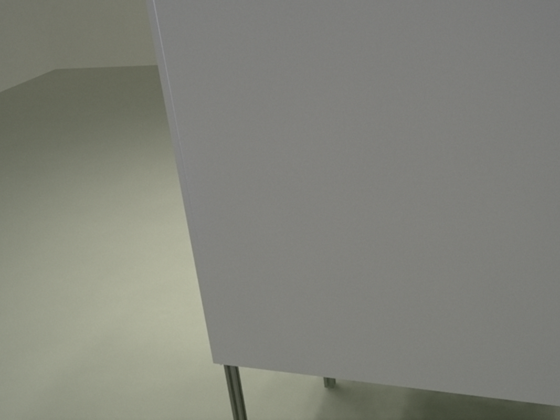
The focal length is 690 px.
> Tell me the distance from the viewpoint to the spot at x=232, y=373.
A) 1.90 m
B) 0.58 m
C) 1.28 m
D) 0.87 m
A) 1.90 m
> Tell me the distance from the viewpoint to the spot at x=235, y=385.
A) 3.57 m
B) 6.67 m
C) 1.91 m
C) 1.91 m
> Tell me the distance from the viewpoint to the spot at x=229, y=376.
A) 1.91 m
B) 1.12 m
A) 1.91 m
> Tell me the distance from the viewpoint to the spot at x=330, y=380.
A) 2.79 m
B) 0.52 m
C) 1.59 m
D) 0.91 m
A) 2.79 m
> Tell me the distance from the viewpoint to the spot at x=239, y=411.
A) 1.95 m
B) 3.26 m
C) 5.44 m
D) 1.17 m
A) 1.95 m
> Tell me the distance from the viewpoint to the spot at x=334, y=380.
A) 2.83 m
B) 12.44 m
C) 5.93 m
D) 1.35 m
A) 2.83 m
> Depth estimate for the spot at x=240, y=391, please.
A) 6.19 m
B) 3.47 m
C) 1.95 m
C) 1.95 m
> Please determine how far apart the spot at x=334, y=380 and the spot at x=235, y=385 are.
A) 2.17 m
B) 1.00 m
B) 1.00 m
